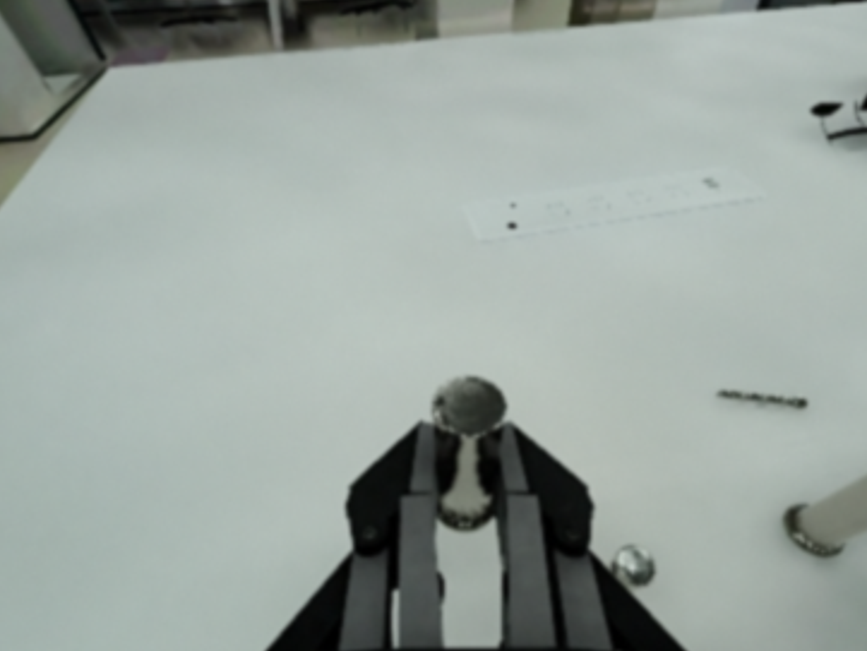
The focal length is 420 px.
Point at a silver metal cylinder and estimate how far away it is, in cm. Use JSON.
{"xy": [467, 450], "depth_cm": 11.0}
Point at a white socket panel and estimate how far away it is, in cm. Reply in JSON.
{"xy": [628, 195], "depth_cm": 41.1}
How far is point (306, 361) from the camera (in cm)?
29.2
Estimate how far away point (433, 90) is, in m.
0.594
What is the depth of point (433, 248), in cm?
36.9
